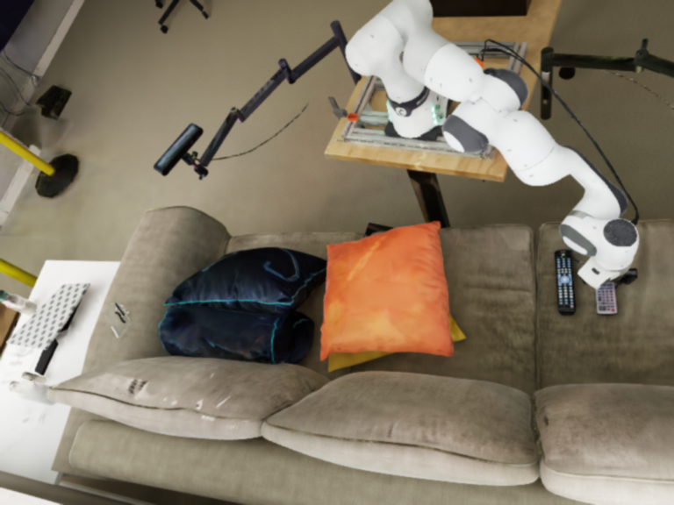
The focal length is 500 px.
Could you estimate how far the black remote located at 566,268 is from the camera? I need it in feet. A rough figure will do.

5 ft.

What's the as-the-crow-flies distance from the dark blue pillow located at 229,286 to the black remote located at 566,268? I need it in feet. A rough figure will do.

3 ft.

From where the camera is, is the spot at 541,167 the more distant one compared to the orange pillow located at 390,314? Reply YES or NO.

NO.

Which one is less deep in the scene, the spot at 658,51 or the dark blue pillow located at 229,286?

The dark blue pillow located at 229,286.

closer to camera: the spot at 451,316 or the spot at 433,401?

The spot at 433,401.

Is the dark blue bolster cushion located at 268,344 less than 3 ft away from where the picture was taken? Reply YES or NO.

NO.

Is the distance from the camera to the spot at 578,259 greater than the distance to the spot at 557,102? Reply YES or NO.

NO.

